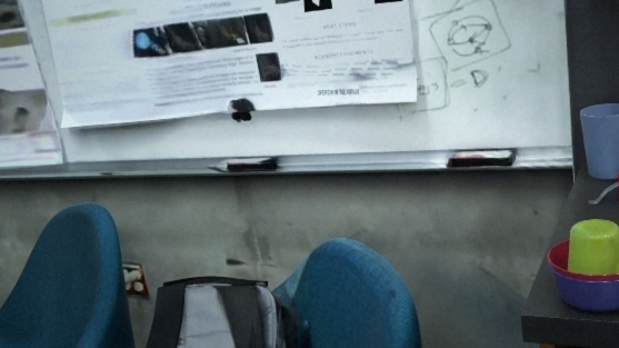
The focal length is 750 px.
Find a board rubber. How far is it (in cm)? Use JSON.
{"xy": [482, 161], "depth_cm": 163.3}
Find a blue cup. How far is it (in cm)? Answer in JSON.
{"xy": [616, 127], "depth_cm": 130.2}
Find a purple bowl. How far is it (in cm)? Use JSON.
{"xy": [599, 296], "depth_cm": 90.2}
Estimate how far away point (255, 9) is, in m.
1.783
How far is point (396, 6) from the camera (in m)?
1.621
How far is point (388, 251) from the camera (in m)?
1.906
